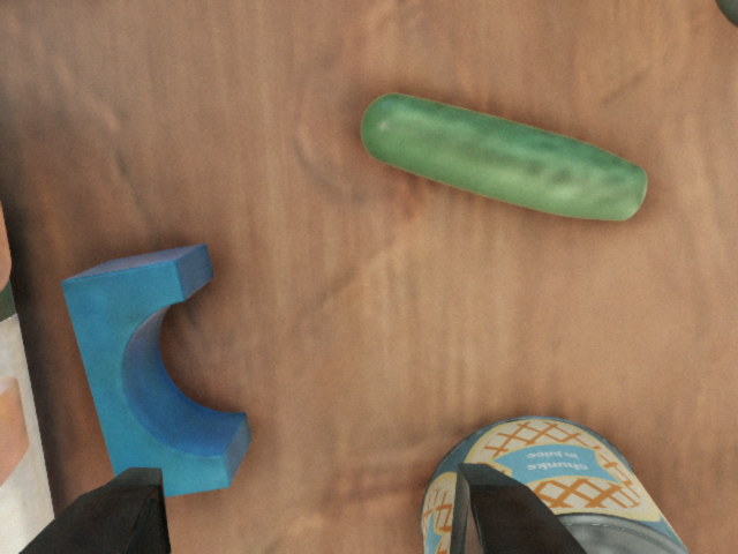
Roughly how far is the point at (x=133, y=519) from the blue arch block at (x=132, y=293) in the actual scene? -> roughly 72 millimetres
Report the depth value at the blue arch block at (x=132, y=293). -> Looks like 165 millimetres.
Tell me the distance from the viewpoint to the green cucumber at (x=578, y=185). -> The camera is 165 millimetres from the green cucumber at (x=578, y=185).
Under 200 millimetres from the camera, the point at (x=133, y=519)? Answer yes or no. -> Yes
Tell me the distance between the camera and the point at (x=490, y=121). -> Estimated at 166 millimetres.
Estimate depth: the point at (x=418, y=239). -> It's 189 millimetres away.
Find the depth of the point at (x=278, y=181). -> Approximately 187 millimetres.
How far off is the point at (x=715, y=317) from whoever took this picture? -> It's 190 millimetres away.
